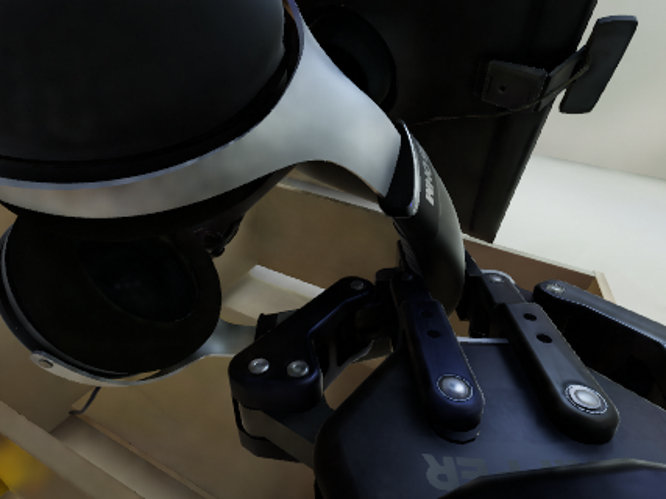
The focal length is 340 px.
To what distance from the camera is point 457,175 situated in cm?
45.5

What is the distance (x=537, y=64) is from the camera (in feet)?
1.011

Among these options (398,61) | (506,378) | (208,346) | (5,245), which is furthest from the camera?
(398,61)

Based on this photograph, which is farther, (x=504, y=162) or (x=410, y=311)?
(x=504, y=162)

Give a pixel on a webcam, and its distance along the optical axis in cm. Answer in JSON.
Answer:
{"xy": [517, 78], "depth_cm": 29.7}

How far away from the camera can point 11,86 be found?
0.220ft

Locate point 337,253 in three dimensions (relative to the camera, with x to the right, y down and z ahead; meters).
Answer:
(0.013, 0.009, 0.829)

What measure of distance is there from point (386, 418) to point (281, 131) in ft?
0.230

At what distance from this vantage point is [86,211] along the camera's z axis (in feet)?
0.265

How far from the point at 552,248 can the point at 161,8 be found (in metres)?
1.431

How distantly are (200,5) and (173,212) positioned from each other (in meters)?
0.047

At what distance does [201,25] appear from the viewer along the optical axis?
0.075 meters

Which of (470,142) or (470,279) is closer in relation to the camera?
(470,279)

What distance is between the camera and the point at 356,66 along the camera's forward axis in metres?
0.372

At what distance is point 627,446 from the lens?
0.064 meters

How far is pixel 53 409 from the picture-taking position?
54.1cm

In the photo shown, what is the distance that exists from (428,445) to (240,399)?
4.5 centimetres

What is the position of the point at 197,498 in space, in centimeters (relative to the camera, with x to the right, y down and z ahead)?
(-19.9, 36.6, 51.4)
